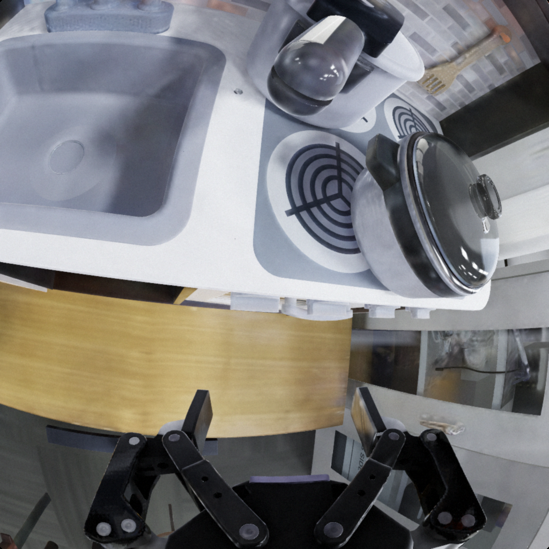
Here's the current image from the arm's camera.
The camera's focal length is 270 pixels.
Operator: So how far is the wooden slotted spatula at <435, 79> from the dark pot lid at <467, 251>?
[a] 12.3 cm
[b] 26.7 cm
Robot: [b] 26.7 cm
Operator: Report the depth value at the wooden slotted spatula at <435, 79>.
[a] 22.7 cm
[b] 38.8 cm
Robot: [a] 22.7 cm
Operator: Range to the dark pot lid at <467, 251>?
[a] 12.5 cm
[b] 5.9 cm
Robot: [a] 12.5 cm
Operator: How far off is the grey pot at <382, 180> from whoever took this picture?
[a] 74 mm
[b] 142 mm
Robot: [b] 142 mm
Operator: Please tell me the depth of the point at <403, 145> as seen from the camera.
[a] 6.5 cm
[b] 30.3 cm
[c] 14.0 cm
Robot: [c] 14.0 cm
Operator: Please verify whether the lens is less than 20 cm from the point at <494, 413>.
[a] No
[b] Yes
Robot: [a] No
